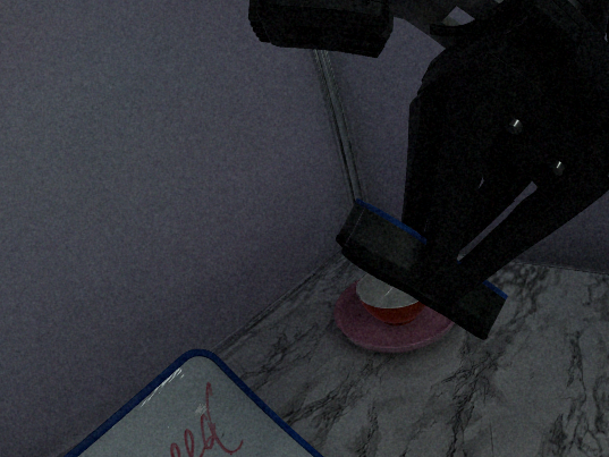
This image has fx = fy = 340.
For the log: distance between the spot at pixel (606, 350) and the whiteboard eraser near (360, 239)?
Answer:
0.444 m
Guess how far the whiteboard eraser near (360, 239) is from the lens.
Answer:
0.108 m
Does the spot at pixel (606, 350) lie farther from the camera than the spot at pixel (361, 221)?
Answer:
Yes
